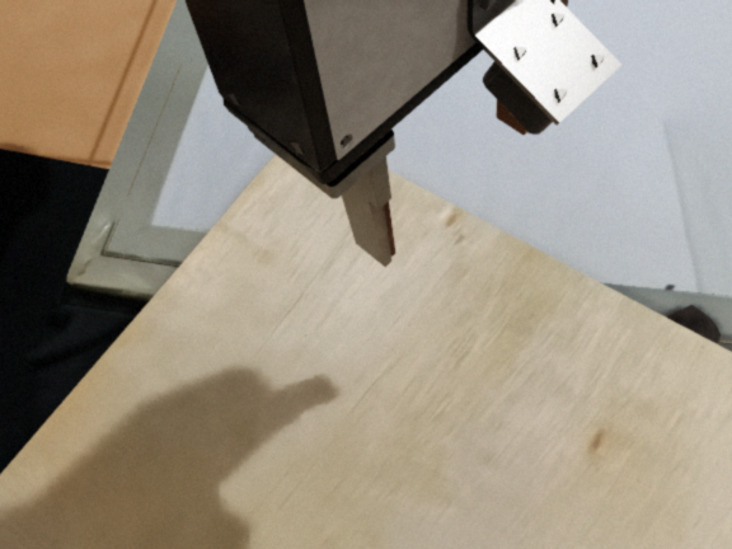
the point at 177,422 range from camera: 49.5 centimeters
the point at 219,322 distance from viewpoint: 52.4 centimeters
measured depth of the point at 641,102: 57.8 centimeters
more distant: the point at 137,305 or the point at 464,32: the point at 137,305
